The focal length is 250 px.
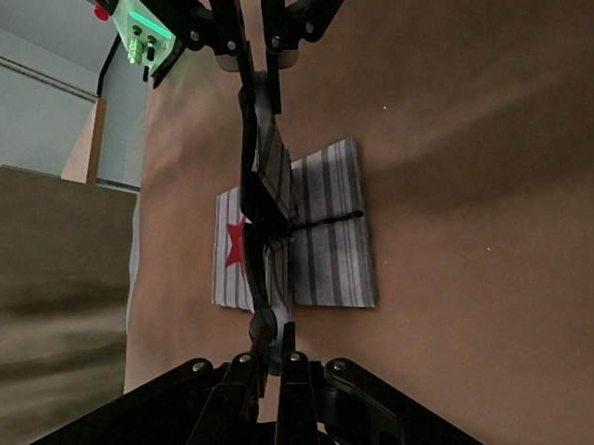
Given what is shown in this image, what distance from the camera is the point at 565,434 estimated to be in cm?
13.1

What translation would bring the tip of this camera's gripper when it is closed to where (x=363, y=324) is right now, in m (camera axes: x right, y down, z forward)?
(0.066, 0.014, 0.053)

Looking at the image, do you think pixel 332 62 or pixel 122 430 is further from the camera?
pixel 332 62

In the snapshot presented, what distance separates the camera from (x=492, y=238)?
0.16 meters

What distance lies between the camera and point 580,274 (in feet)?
0.44

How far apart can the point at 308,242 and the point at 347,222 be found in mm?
45

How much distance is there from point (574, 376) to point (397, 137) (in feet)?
0.59

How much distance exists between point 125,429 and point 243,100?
0.585ft

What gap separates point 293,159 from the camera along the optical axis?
0.936 ft

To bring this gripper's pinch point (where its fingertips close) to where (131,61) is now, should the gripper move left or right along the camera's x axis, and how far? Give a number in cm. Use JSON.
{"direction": "left", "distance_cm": 35.7}

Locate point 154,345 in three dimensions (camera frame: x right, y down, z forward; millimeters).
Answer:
(-264, 227, 450)

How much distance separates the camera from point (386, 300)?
19.7 cm

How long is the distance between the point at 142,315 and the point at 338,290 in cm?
48.0

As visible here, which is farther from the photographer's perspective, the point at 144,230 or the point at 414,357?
the point at 144,230

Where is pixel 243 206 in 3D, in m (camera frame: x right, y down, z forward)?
(-0.039, -0.012, 0.177)

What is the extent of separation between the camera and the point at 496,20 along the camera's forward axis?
0.18 m

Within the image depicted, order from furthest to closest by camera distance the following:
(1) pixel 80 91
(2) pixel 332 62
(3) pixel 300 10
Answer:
(1) pixel 80 91 > (2) pixel 332 62 > (3) pixel 300 10

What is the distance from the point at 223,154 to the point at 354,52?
9.10 inches

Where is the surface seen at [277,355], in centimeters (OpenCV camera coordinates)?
(-1.2, 7.6, 14.1)

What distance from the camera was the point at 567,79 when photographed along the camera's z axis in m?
0.15

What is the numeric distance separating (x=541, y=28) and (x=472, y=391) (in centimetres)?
23.3

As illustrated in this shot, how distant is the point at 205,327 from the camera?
0.35 meters

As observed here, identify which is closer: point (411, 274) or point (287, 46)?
point (287, 46)

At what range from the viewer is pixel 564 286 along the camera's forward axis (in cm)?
13.8

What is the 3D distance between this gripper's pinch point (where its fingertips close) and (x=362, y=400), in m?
0.07

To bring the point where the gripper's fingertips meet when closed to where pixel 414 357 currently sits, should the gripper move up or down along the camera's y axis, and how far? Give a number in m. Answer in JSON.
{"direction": "down", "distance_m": 0.026}

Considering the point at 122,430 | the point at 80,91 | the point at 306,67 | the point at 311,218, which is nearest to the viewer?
the point at 122,430
